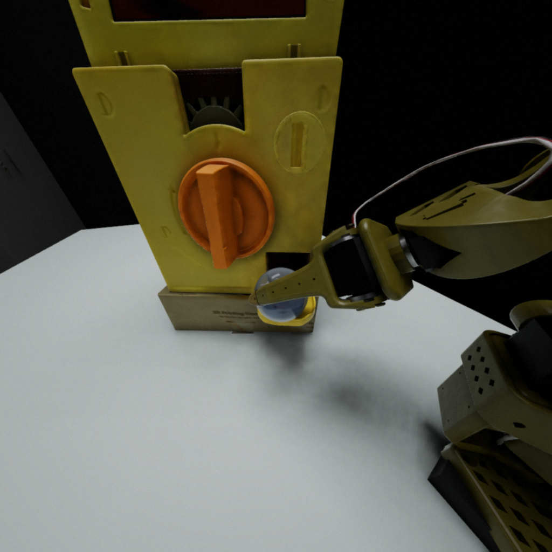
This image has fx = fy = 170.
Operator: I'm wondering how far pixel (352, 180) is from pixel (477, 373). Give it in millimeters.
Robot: 1763 mm
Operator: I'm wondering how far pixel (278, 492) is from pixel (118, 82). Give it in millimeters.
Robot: 329 mm
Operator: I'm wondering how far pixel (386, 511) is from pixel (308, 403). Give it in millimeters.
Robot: 81 mm
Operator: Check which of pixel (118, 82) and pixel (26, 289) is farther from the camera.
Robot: Pixel (26, 289)
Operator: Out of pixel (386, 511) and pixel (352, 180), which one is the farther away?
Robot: Pixel (352, 180)
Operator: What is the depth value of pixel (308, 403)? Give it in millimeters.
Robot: 178 mm
